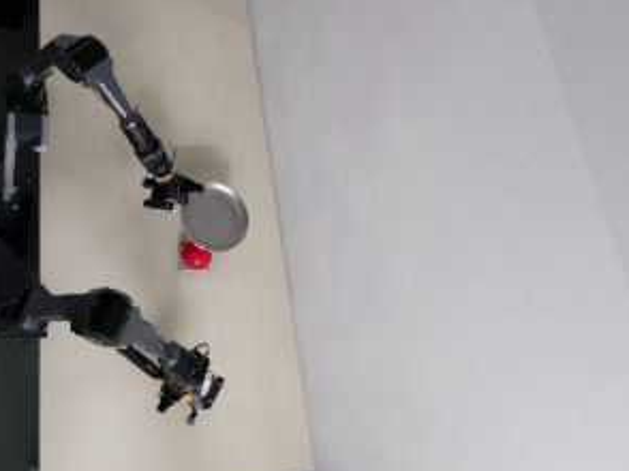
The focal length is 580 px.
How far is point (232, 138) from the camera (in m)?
1.84
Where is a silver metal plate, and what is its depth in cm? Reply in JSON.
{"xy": [210, 221], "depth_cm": 157.7}
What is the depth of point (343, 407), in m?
1.46
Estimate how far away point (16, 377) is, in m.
2.01
